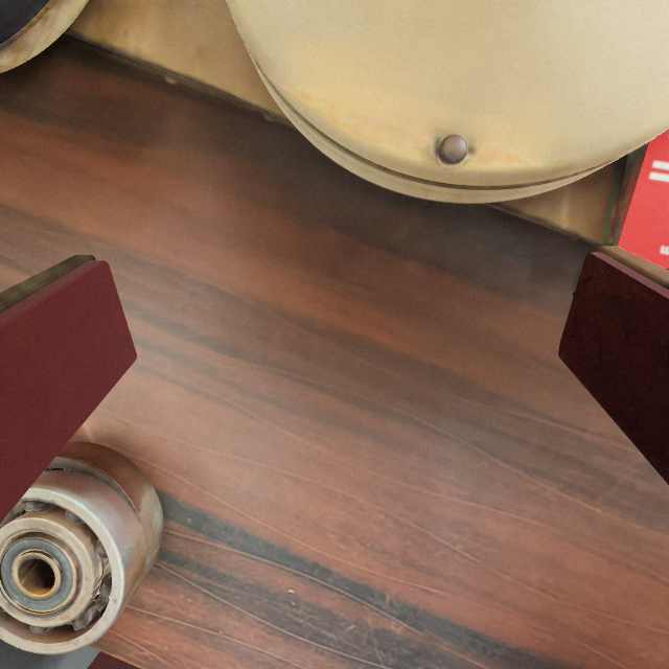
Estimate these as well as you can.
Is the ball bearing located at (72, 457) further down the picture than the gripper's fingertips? yes
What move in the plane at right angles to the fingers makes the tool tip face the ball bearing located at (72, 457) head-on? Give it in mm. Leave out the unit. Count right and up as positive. [-119, -102]
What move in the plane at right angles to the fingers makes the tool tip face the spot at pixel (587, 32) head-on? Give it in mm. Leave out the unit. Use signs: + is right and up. [65, 51]
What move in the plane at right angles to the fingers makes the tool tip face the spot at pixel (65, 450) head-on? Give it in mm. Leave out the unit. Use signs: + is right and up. [-126, -103]
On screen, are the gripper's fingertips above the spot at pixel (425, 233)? no
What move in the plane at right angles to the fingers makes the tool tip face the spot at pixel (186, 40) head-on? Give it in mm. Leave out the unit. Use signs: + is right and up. [-66, 58]
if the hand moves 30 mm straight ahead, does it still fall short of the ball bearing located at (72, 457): yes
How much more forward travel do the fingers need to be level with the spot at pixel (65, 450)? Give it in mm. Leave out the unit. 63
